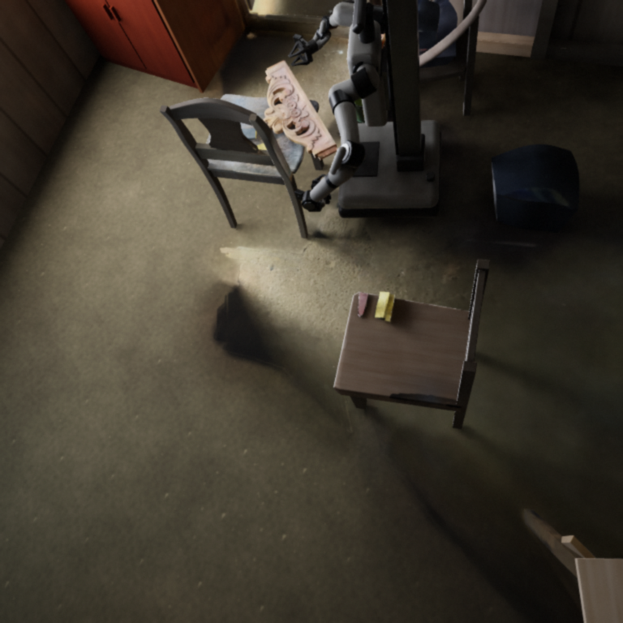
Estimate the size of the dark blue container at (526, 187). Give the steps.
Physical size ≈ 39.7 cm
Edge pixels: (535, 144), (535, 230)
Apparent size = 230 − 144 = 86 px
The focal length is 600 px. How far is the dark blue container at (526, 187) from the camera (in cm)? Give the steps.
Distance from the camera = focal length × physical size ÷ apparent size = 600 × 39.7 ÷ 86 = 277.0 cm
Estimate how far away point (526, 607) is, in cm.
229.3
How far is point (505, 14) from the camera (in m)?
3.070
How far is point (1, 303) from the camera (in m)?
3.261
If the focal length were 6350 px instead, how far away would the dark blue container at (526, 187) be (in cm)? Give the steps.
Distance from the camera = focal length × physical size ÷ apparent size = 6350 × 39.7 ÷ 86 = 2931.3 cm
